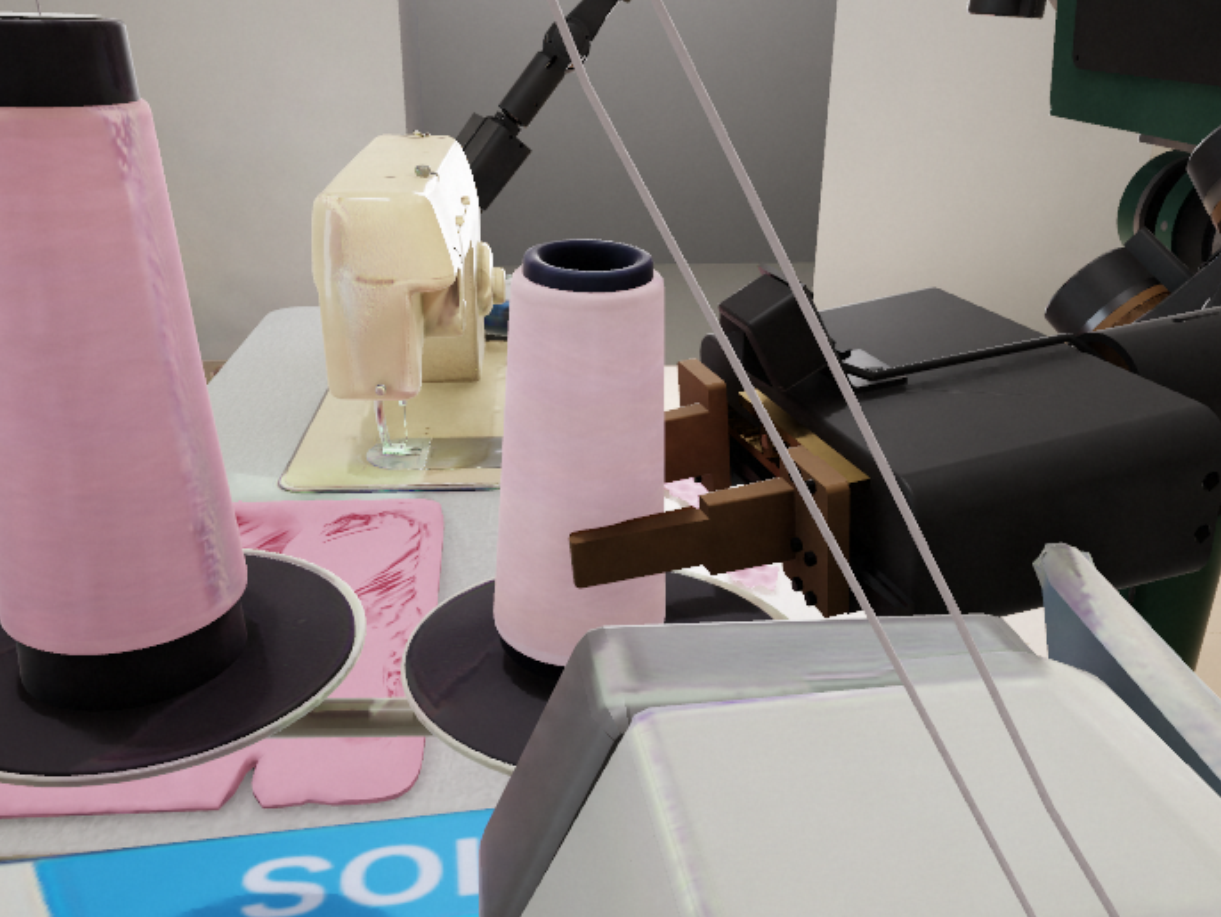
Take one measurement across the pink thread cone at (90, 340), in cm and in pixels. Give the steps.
Actual span ≈ 17.2 cm
Opposite edges: (50, 12), (136, 706)
Span in pixels = sqrt((136 - 50)^2 + (706 - 12)^2) = 699 px
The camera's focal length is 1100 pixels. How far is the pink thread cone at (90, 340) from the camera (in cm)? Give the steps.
Distance = focal length * actual span / span in pixels = 1100 * 17.2 / 699 = 27.1 cm
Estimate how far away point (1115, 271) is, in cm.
67.5
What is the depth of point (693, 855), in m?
0.157
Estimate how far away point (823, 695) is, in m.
0.194
